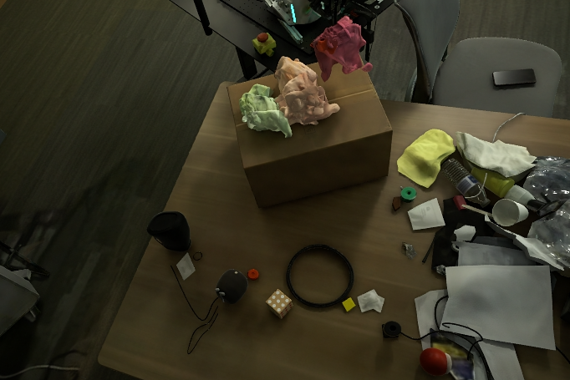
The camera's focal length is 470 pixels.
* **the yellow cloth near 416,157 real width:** 0.13 meters.
